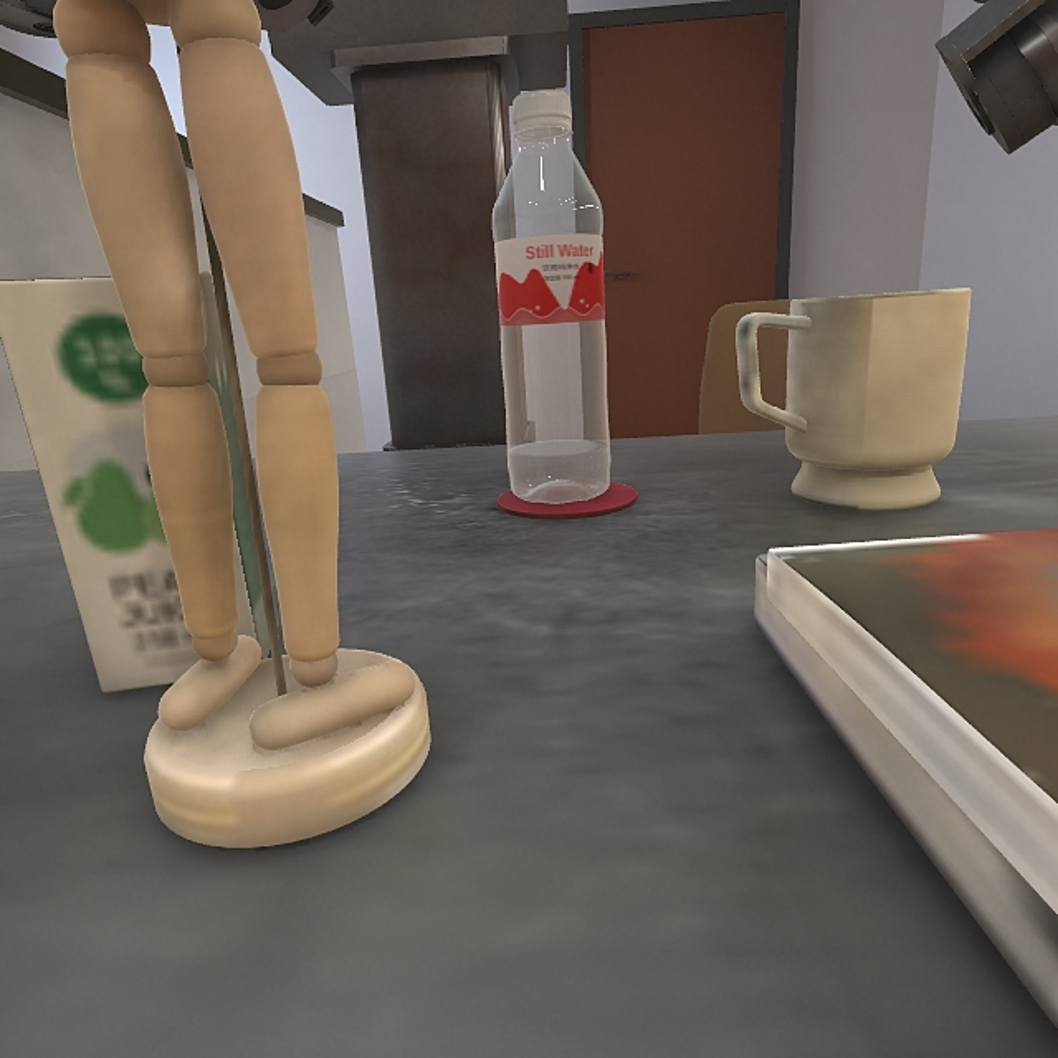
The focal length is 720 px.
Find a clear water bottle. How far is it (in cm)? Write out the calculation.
Pixel: (546, 238)
Edge pixels: (544, 125), (557, 503)
Size in pixels = sqrt((557 - 544)**2 + (503 - 125)**2) = 378 px
True size ~ 20.1 cm
Distance from the camera = focal length * true size / size in pixels = 720 * 20.1 / 378 = 38.3 cm
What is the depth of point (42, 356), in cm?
20.6
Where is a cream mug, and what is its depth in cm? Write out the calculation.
Pixel: (862, 381)
Edge pixels: (852, 296), (866, 510)
Size in pixels = sqrt((866 - 852)**2 + (510 - 296)**2) = 214 px
True size ~ 11.1 cm
Distance from the camera = focal length * true size / size in pixels = 720 * 11.1 / 214 = 37.3 cm
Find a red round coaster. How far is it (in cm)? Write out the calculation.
Pixel: (624, 500)
Edge pixels: (499, 507), (638, 496)
Size in pixels = sqrt((638 - 499)**2 + (507 - 496)**2) = 139 px
True size ~ 8.3 cm
Distance from the camera = focal length * true size / size in pixels = 720 * 8.3 / 139 = 43.0 cm
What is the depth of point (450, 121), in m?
0.68
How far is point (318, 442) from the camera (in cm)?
16.0
